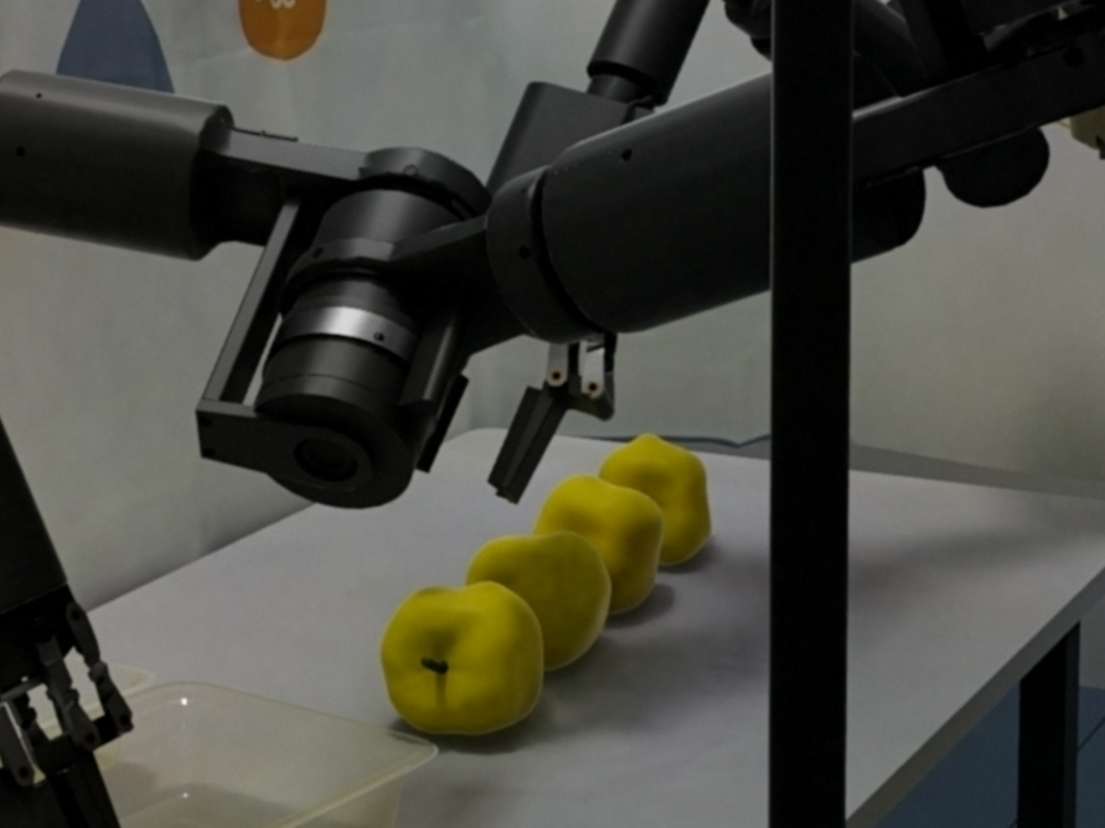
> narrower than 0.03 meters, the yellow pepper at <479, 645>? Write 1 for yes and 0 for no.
0
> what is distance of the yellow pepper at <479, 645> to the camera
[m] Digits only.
1.37
